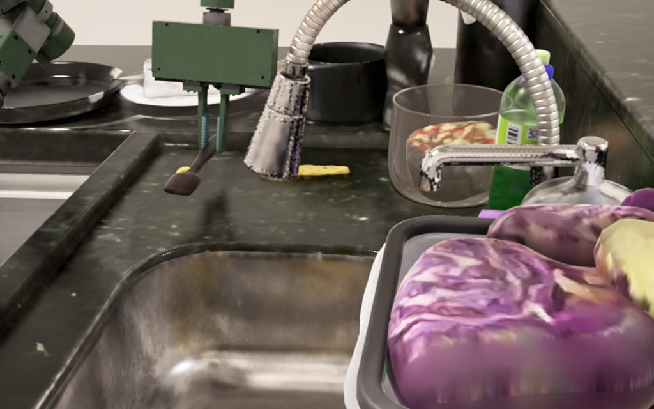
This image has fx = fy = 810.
Which one is closer to the lens, the point at (36, 142) or the flexible tap seen at (268, 154), in this image? Use a full sentence.
Answer:
Between the point at (36, 142) and the flexible tap seen at (268, 154), the lens is nearest to the flexible tap seen at (268, 154).
Check whether the distance from the camera to the dark spatula seen at (181, 184) exceeds 700 mm. Yes or no?
Answer:
Yes.
How far is the chrome fixture seen at (591, 167) to the point at (310, 129) in millimeters? Use a full sentence.
Answer:
The vector from the chrome fixture seen at (591, 167) to the point at (310, 129) has a length of 744 mm.
Camera distance of the chrome fixture seen at (591, 167) in millimeters? Use a full sentence.
Answer:
In this image, the depth of the chrome fixture seen at (591, 167) is roughly 493 mm.
Determine whether the point at (559, 56) or the point at (491, 287) is closer to the camera. Use a full sentence.
Answer:
In the comparison between the point at (559, 56) and the point at (491, 287), the closer to the camera is the point at (491, 287).
How much distance separates the camera from the point at (591, 8) in millimeters? Use a full sentence.
Answer:
The distance between the lens and the point at (591, 8) is 1043 mm.
Judge whether the point at (373, 277) lies more than 200 mm away from the camera. Yes or no?
Answer:
Yes.
